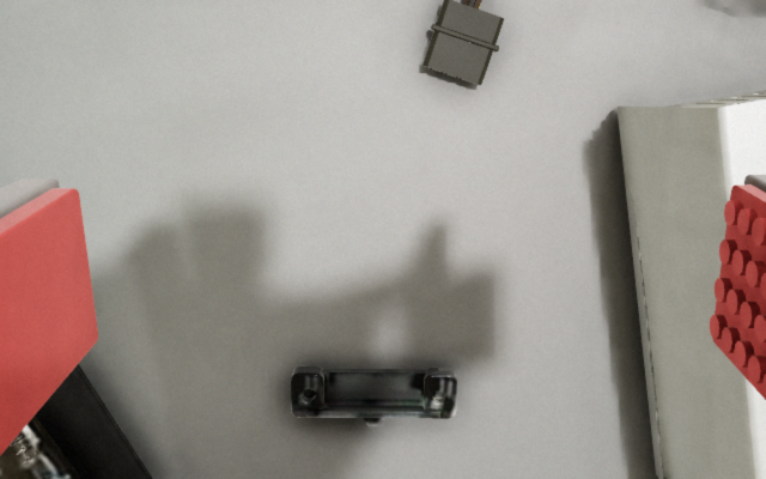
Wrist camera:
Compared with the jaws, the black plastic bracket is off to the left.
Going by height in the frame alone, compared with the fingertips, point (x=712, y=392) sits lower.
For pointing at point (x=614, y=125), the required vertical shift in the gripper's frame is down.
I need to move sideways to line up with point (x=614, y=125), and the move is 7.7 cm to the right.
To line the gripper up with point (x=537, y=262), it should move 5.2 cm to the right and 6.1 cm down.
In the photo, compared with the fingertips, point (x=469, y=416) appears lower.
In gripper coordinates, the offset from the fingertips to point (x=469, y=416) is 2.8 cm to the right, 12.0 cm down and 15.1 cm forward.
